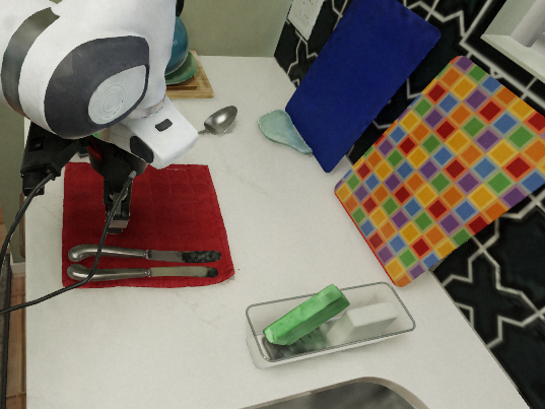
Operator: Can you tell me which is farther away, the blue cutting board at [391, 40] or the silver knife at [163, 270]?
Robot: The blue cutting board
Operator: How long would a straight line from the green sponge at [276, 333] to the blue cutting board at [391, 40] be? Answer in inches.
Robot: 22.5 in
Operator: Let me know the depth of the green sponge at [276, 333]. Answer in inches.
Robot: 20.1 in
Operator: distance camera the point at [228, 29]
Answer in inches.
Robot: 42.4 in
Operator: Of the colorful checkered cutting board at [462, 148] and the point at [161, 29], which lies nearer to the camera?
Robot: The point at [161, 29]
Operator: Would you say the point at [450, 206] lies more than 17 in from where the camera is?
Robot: Yep
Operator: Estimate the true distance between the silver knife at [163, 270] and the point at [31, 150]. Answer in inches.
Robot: 11.1 in
